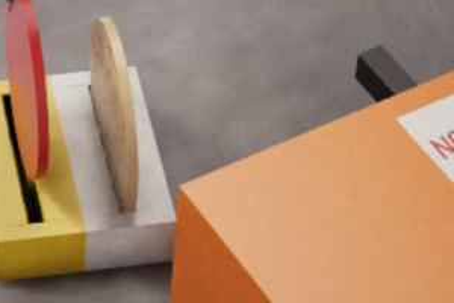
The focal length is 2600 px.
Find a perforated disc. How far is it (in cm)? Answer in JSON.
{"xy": [108, 68], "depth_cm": 145.7}
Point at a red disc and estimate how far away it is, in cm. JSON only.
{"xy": [26, 53], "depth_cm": 141.0}
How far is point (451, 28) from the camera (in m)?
1.624
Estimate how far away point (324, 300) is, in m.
1.326
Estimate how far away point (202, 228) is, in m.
1.372
